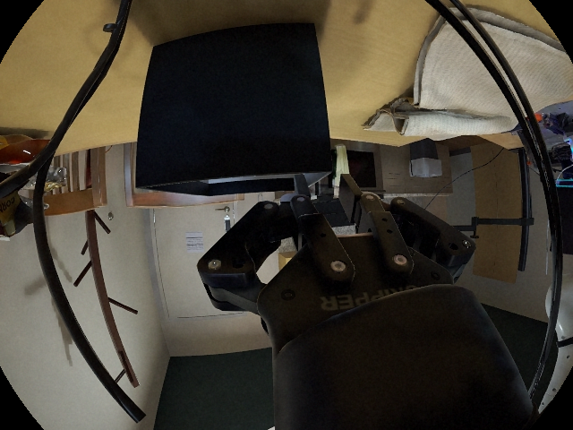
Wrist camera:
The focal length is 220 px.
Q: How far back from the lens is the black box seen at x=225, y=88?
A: ~115 mm
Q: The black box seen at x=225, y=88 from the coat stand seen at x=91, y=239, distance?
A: ~1000 mm
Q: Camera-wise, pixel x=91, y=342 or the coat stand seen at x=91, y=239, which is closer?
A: the coat stand seen at x=91, y=239
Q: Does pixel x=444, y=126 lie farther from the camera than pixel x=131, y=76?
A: yes
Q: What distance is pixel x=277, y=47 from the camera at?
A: ~114 mm
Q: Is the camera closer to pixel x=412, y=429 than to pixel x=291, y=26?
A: yes
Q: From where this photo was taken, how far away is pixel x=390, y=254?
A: ~79 mm
